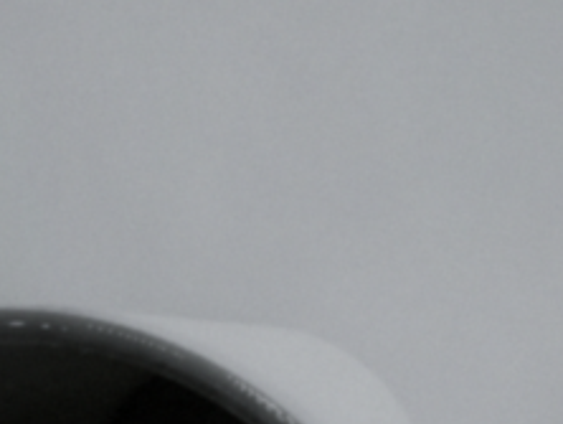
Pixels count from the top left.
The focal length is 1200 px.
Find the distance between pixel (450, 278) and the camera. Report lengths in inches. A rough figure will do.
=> The camera is separated from pixel (450, 278) by 13 in.
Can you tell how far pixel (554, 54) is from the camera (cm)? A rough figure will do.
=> In this image, the depth of pixel (554, 54) is roughly 35 cm.
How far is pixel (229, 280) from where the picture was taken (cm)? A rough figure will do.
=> In this image, the depth of pixel (229, 280) is roughly 29 cm.
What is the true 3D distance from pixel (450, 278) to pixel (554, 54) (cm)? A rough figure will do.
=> As the crow flies, pixel (450, 278) to pixel (554, 54) is 8 cm.
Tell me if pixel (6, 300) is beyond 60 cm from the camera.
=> Nope
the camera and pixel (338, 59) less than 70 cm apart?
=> Yep
